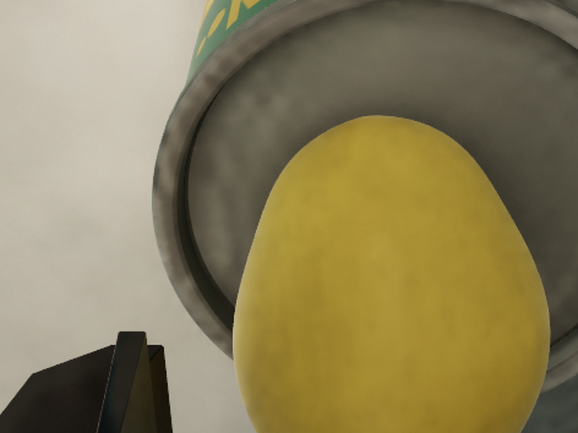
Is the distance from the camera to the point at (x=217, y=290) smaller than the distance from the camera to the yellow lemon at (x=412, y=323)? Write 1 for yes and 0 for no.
0
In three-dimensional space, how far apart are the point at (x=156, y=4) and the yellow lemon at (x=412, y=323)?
~98 mm
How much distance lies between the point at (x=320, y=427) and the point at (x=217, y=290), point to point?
~45 mm
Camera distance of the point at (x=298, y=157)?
~153 mm
